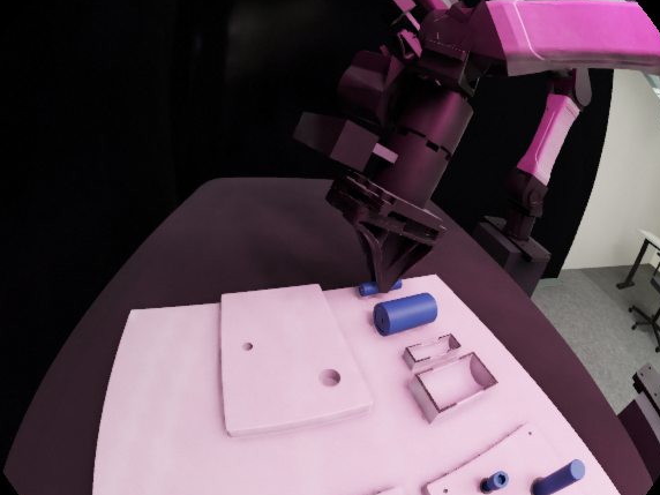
Judging by the image, how wide do you think the large blue cylinder near (402,319) is? Answer in a sentence.
To fit around the large blue cylinder near (402,319), the fingers should spread 3.2 cm.

Next: overall length of the large blue cylinder near (402,319). Answer in a sentence.
Lengthwise, the large blue cylinder near (402,319) comes in at around 6.5 cm.

which is nearer, the large blue cylinder near (402,319) or the blue cylinder near (538,484)
Answer in a sentence.
Between the large blue cylinder near (402,319) and the blue cylinder near (538,484), the one closer to the camera is the blue cylinder.

